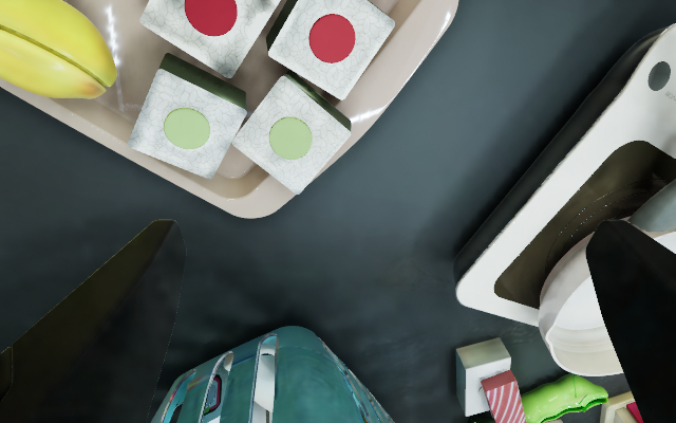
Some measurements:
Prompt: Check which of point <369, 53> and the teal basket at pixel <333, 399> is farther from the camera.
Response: The teal basket at pixel <333, 399>.

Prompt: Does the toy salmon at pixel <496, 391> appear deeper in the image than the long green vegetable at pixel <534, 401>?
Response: nope

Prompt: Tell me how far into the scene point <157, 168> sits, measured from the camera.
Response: Estimated at 8.0 in.

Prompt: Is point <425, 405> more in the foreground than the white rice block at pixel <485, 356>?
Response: nope

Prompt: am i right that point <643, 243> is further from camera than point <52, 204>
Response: nope

